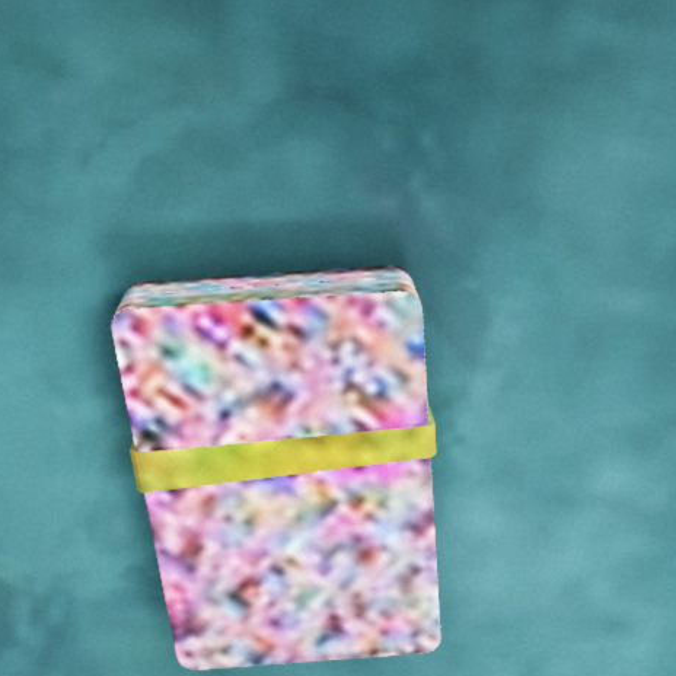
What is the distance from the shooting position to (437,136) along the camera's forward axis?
171mm

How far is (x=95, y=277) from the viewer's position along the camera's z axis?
0.582ft

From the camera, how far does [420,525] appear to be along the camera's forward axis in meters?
0.185

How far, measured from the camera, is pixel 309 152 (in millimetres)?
171

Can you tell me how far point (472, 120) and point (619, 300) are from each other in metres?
0.047

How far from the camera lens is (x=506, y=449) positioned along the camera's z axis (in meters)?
0.197

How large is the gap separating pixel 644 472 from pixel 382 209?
8.2 centimetres

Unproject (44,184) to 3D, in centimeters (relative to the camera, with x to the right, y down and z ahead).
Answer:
(-5.5, -2.9, 17.0)

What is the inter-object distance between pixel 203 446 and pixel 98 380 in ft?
0.092

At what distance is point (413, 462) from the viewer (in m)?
0.179

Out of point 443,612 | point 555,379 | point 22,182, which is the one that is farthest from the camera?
point 443,612

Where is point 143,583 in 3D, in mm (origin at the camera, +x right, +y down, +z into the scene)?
(-44, 55, 205)

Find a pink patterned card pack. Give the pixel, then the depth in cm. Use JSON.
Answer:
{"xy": [235, 421], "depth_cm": 17.4}

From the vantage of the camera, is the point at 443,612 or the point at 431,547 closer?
the point at 431,547

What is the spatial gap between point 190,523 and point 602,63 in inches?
4.56

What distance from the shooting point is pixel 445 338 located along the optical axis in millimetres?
186

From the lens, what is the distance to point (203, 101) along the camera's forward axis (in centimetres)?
16.6
